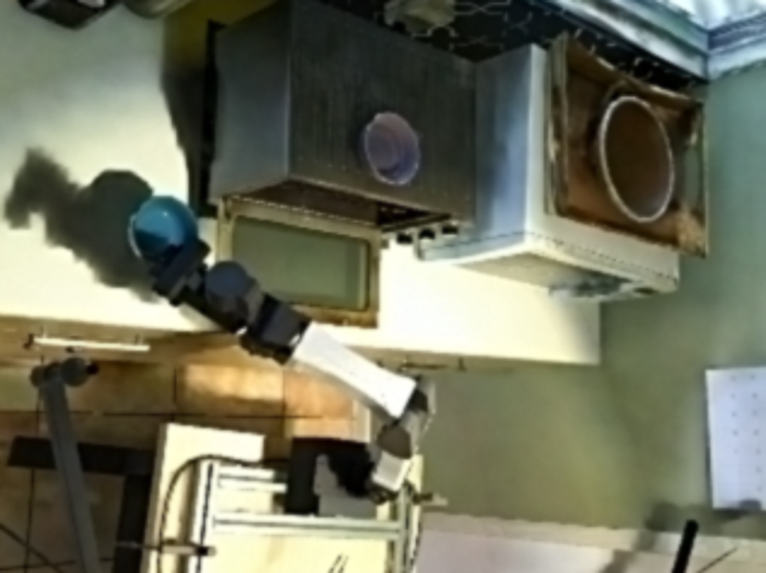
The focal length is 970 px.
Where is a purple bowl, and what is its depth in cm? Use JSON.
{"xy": [385, 160], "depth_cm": 159.3}
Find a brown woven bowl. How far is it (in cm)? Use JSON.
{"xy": [634, 168], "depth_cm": 202.0}
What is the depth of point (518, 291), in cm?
220.8
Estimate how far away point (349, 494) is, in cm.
177.8
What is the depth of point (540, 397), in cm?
252.6
